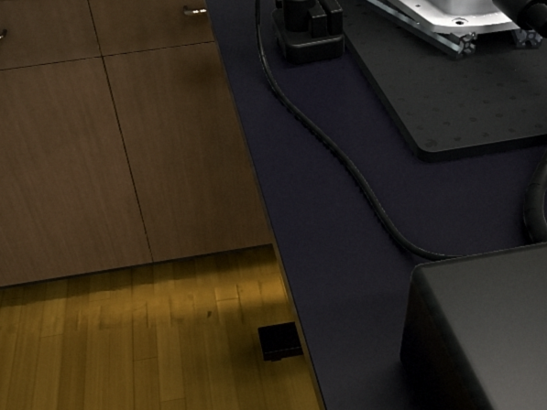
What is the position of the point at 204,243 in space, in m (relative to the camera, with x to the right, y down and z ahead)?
(-0.174, 0.098, 1.536)

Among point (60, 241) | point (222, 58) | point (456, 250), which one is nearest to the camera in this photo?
point (456, 250)

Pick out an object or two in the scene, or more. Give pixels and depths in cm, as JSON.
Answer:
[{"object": "brown wooden cabinet", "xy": [68, 170], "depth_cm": 131.7}]

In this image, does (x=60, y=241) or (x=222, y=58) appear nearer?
(x=222, y=58)

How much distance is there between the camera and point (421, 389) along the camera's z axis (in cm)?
35.8

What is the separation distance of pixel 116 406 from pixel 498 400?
3.975ft

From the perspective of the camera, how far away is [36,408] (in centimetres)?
134.4

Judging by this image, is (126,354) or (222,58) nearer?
(222,58)

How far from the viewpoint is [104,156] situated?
131.1cm

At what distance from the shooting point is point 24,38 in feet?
3.652

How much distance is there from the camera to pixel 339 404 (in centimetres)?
37.5

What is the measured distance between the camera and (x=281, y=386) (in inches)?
53.84

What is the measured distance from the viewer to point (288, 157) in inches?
22.41

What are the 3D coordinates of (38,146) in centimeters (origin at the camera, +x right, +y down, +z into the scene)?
(-49.4, -12.2, 126.5)

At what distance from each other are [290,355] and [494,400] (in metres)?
1.089

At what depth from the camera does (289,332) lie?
1.356 metres

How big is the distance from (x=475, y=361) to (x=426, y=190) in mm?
250

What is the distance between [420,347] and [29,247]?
1.276 metres
